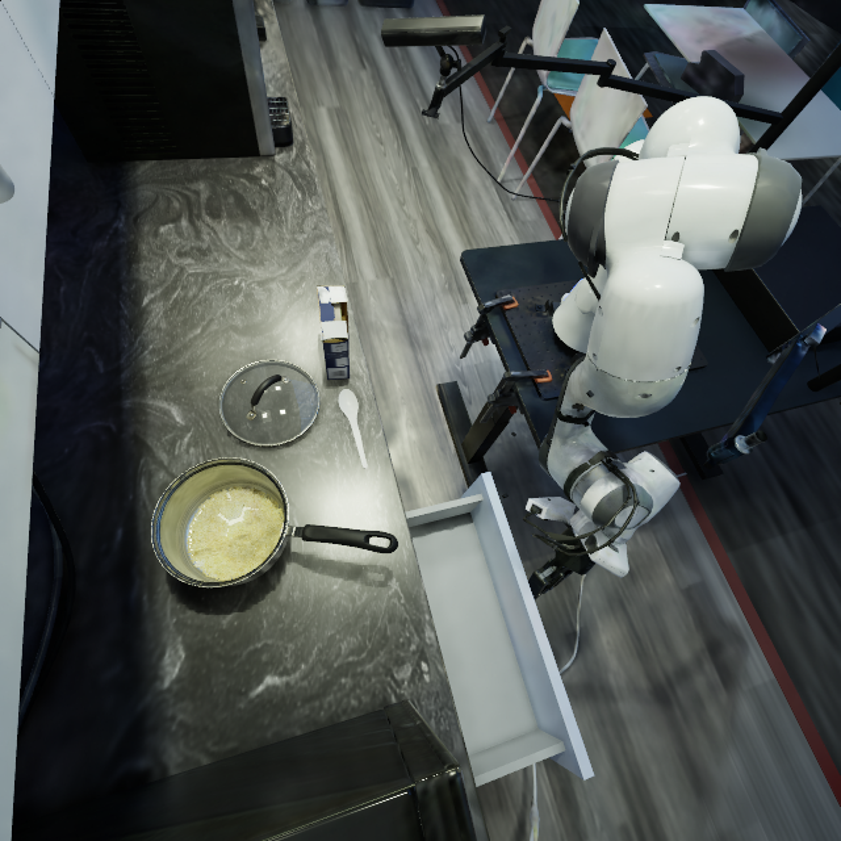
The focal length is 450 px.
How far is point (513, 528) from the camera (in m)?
1.664
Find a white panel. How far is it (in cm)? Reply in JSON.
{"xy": [37, 36], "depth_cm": 38.1}
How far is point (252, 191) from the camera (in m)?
0.997
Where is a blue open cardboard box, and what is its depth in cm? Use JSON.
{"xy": [334, 346], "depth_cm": 72.7}
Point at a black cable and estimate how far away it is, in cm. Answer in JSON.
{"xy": [37, 687], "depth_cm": 57.4}
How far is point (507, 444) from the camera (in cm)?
180.6
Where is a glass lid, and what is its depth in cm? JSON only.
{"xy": [292, 401], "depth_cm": 77.6}
